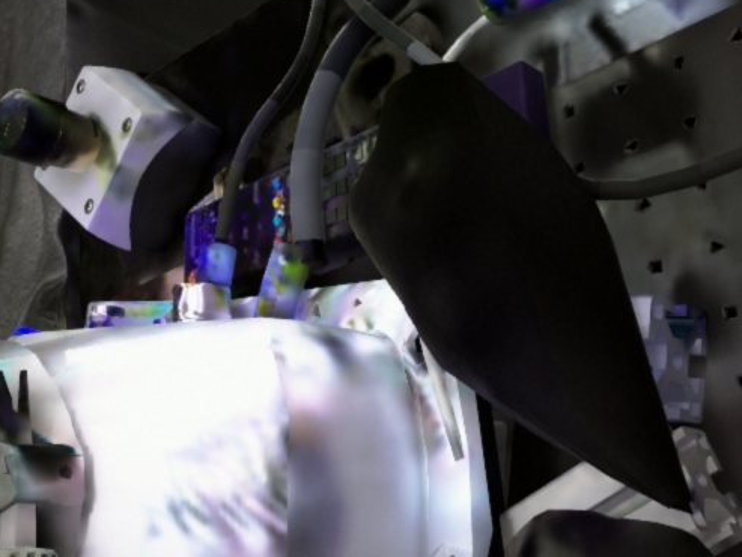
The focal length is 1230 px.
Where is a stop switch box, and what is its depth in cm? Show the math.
Pixel: (103, 179)
Opposite edges: (4, 96), (193, 195)
Size in pixels = sqrt((193 - 4)**2 + (195 - 96)**2) = 213 px
Actual size ~ 11.3 cm
Distance = focal length * actual size / size in pixels = 1230 * 11.3 / 213 = 65.3 cm
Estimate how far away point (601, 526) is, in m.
0.378
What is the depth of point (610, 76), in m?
0.495
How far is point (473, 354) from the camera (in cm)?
39.4
